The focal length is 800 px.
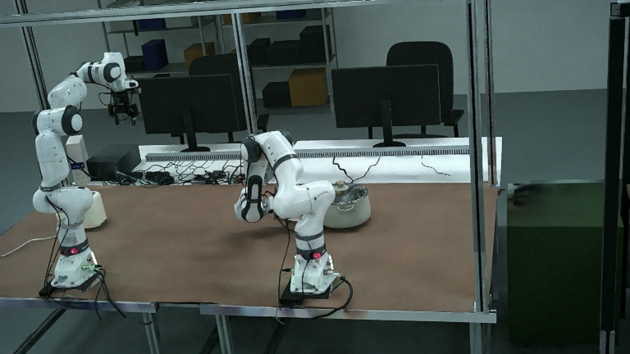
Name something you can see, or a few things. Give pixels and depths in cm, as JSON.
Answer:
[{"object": "clear glass pot lid", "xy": [340, 187], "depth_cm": 363.8}]

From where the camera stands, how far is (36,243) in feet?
12.599

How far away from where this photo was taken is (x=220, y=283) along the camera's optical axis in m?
3.289

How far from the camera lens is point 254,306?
309.3 cm

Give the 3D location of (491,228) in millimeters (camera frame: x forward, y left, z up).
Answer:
(3488, -771, -224)

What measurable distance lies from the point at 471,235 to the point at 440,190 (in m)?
0.521

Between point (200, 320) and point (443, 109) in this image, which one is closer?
point (200, 320)

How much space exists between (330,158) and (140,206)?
3.641ft

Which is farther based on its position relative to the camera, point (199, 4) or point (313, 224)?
point (313, 224)

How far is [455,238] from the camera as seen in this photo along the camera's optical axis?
11.277ft

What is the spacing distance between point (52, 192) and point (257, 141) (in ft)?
2.892

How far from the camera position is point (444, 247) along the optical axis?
3365 mm

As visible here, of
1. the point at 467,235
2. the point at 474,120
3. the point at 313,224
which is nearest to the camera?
the point at 474,120

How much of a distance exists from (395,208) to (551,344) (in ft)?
3.383

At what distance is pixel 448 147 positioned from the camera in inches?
174.24

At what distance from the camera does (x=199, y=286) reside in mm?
3279

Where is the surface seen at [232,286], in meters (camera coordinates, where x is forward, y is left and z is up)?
(3.252, 0.335, -0.445)

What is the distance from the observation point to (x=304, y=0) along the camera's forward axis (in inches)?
101.25
